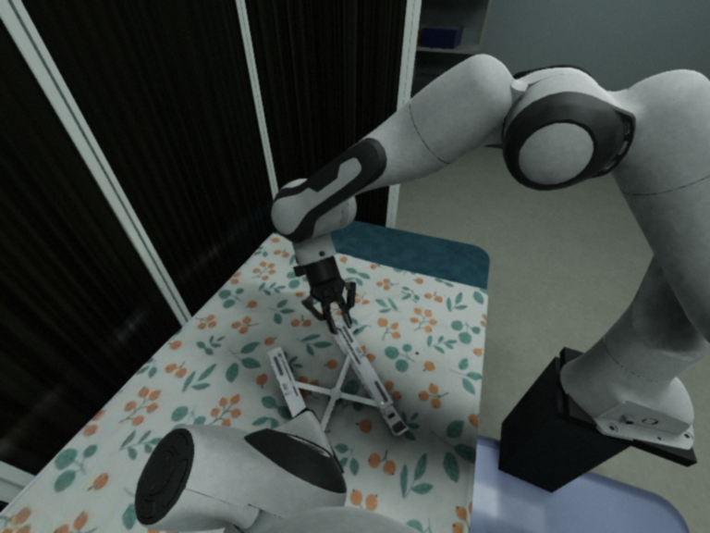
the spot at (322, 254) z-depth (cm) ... 66
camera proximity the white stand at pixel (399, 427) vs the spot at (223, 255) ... white stand at pixel (399, 427)
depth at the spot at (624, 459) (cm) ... 123
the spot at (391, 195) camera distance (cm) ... 167
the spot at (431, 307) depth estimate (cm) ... 84
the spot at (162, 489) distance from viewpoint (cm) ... 26
